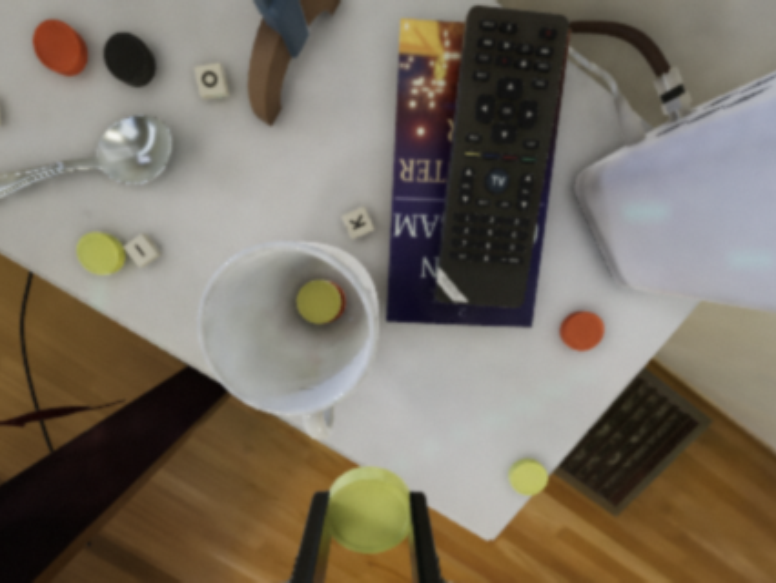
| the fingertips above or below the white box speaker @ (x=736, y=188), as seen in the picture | below |
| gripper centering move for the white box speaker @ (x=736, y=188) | right by 0.156 meters, up by 0.125 meters |
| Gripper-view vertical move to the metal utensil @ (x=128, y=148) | up |
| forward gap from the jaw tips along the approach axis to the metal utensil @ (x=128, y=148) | 0.130 meters |
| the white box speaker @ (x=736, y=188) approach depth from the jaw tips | 0.034 meters |
